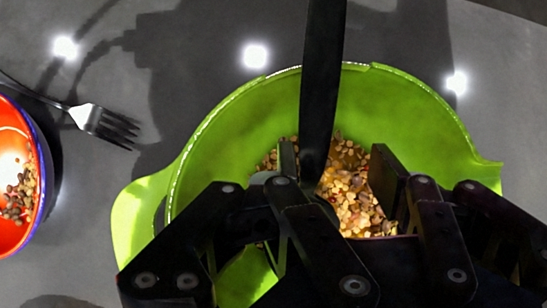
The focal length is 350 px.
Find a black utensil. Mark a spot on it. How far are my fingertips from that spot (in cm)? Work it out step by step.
Where the fingertips would meet: at (331, 160), depth: about 17.1 cm
Black utensil: at (321, 59), depth: about 18.3 cm
Ahead = object depth - fingertip depth = 18.3 - 17.1 = 1.2 cm
Right of the fingertips: about -0.3 cm
Down from the fingertips: about -5.2 cm
Straight-line distance = sqrt(ahead^2 + right^2 + down^2) = sqrt(1.2^2 + (-0.3)^2 + (-5.2)^2) = 5.3 cm
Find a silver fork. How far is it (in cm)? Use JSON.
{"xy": [90, 120], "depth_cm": 26.7}
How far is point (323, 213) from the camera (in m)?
0.097
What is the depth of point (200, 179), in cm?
22.2
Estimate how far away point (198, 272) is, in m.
0.079
